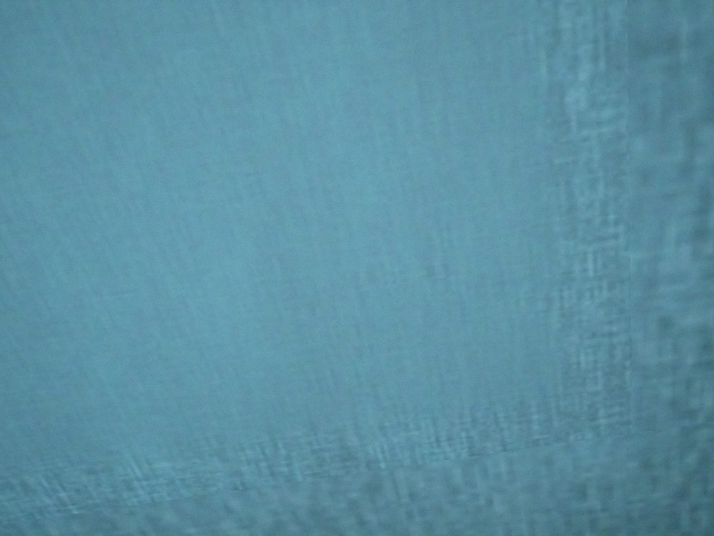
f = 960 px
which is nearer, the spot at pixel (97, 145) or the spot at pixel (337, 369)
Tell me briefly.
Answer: That would be the spot at pixel (97, 145).
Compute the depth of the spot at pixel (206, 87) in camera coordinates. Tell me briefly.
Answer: About 345 millimeters.
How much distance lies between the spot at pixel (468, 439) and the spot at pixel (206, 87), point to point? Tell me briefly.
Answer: Close to 225 millimeters.
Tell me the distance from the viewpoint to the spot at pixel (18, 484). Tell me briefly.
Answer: About 487 millimeters.
